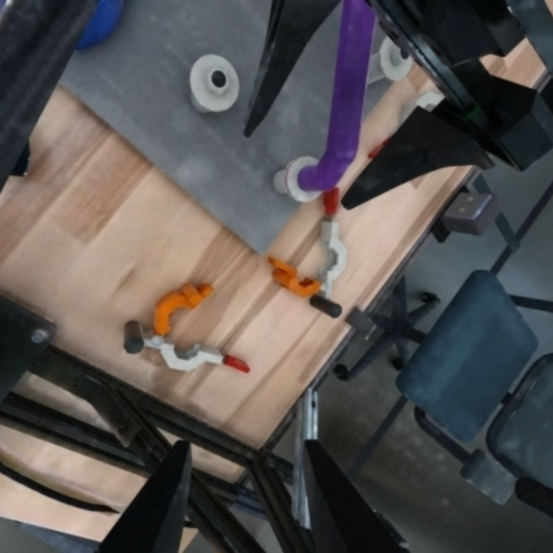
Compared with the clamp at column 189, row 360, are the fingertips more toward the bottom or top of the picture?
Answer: bottom
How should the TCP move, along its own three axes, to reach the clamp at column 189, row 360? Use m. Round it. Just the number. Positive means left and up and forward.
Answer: (0.06, -0.11, 0.21)
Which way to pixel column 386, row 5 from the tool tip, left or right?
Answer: right
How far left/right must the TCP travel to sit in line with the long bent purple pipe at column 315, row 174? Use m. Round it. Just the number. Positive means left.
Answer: -0.06
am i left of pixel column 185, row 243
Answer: nope
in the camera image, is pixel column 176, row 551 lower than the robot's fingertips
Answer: yep
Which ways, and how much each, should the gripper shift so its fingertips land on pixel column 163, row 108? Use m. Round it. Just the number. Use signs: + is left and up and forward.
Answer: (0.07, 0.13, 0.24)
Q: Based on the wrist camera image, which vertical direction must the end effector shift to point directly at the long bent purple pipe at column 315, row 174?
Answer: up
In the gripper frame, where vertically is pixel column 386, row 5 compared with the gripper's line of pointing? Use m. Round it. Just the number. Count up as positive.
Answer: 0.15
